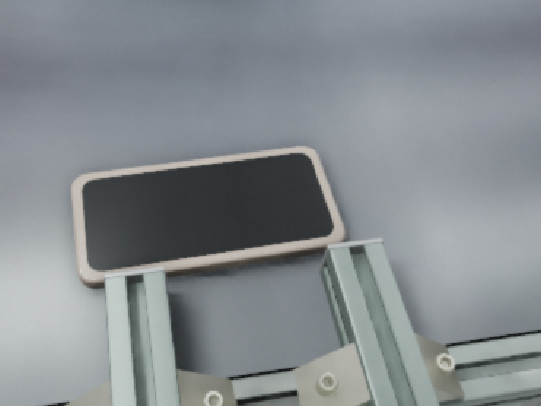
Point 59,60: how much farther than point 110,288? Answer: ~12.5 centimetres
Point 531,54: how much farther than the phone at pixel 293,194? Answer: ~10.8 centimetres
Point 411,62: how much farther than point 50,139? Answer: ~7.2 centimetres
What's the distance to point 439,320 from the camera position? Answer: ~32.3 centimetres
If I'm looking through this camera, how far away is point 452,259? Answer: ~34.7 centimetres
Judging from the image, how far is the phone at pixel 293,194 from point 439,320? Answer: ~10.7 centimetres
